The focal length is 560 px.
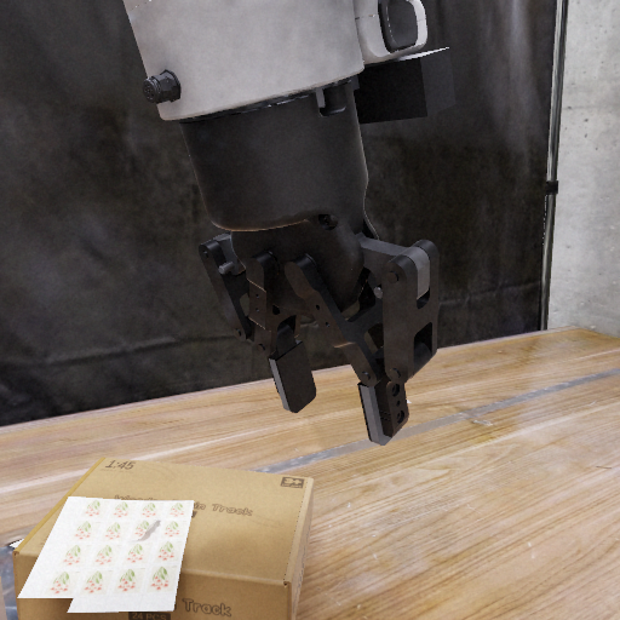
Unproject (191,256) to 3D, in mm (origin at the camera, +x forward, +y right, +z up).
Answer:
(869, -182, 83)

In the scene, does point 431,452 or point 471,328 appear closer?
point 431,452

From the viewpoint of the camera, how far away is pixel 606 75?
1.272 meters

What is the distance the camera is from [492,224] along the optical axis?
1226 mm

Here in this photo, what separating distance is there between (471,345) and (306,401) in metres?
0.928

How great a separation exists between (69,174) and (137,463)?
0.411 metres

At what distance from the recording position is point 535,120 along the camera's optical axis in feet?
4.121

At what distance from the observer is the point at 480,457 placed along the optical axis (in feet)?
2.356

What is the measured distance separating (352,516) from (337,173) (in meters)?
0.450

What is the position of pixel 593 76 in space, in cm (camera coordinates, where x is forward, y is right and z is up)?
(129.7, 65.4, 53.7)

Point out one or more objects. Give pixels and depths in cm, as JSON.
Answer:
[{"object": "postage stamp", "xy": [143, 524], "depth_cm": 43.6}]

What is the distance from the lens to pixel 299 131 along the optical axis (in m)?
0.212

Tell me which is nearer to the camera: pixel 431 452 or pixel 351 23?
pixel 351 23

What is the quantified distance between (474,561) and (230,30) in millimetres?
501

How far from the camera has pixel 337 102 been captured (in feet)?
0.730

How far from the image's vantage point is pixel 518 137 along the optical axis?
1.224 metres

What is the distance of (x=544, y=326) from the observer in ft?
4.506

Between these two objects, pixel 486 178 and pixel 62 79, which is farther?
pixel 486 178
